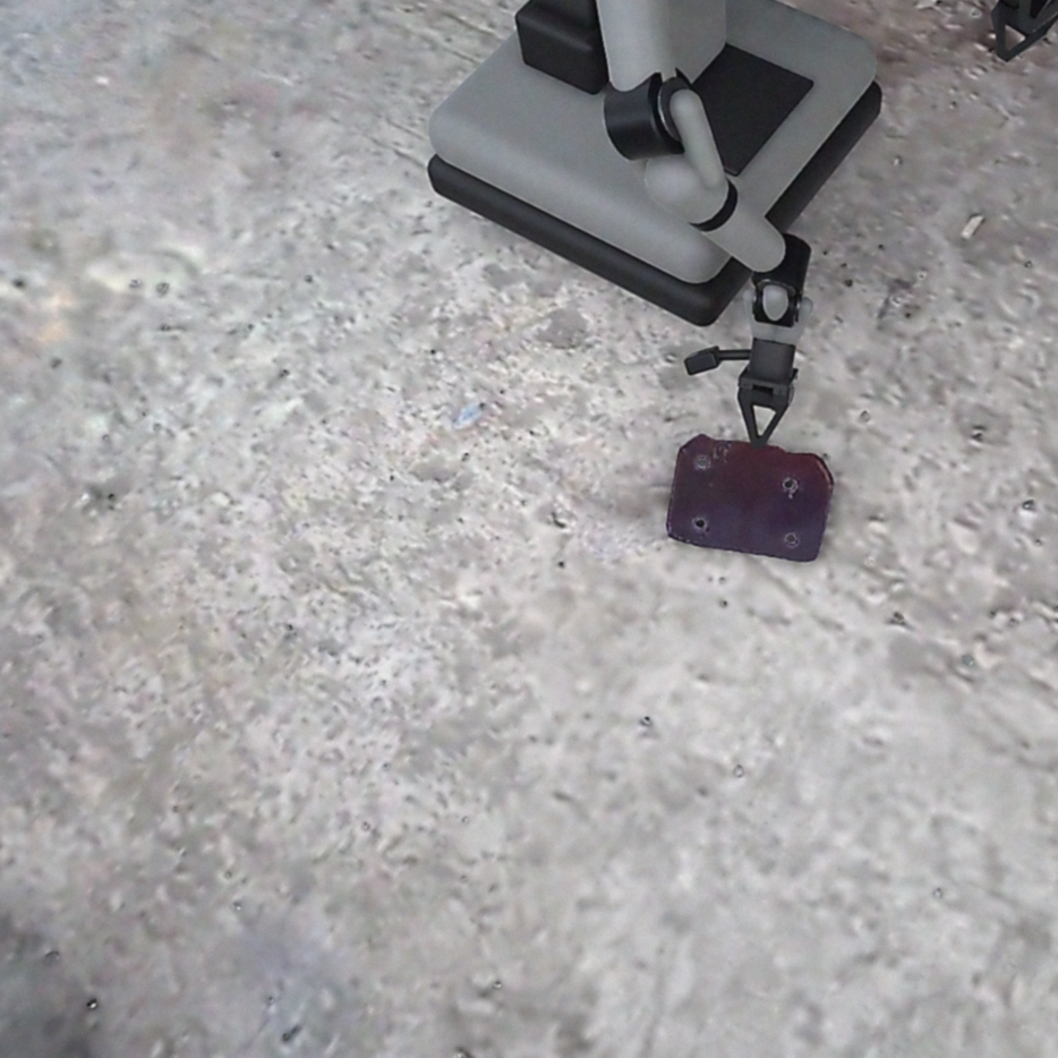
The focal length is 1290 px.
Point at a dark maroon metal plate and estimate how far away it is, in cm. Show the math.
Position in the image: (735, 514)
Endpoints: (672, 485), (828, 510)
Span in pixels = sqrt((828 - 672)^2 + (510 - 485)^2) = 158 px
Real span ≈ 20.6 cm
Distance = focal length * real span / span in pixels = 1290 * 20.6 / 158 = 168.2 cm
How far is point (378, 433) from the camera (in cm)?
175.3
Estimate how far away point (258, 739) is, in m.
1.549
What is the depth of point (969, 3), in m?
2.125
